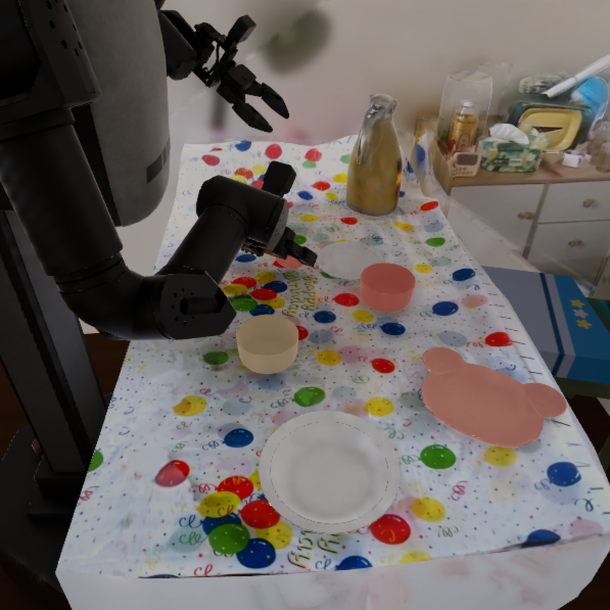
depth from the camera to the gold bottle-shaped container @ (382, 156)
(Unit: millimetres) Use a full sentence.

The gold bottle-shaped container @ (382, 156) is at a depth of 1277 millimeters.

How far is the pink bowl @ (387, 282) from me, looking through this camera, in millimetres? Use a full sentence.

The estimated depth of the pink bowl @ (387, 282) from the camera is 1138 millimeters.

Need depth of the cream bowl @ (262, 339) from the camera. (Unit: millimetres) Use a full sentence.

The cream bowl @ (262, 339) appears at a camera distance of 999 millimeters.

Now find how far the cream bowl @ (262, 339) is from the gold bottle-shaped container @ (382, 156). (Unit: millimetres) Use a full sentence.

In the real scene, the gold bottle-shaped container @ (382, 156) and the cream bowl @ (262, 339) are separated by 564 millimeters, point to point.

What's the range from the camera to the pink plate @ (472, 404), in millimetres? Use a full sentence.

The pink plate @ (472, 404) has a depth from the camera of 887 millimeters.

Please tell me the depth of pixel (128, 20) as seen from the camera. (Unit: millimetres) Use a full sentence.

The depth at pixel (128, 20) is 632 millimeters.

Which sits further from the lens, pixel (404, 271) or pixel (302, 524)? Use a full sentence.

Of pixel (302, 524) and pixel (404, 271), the one sitting further away is pixel (404, 271).

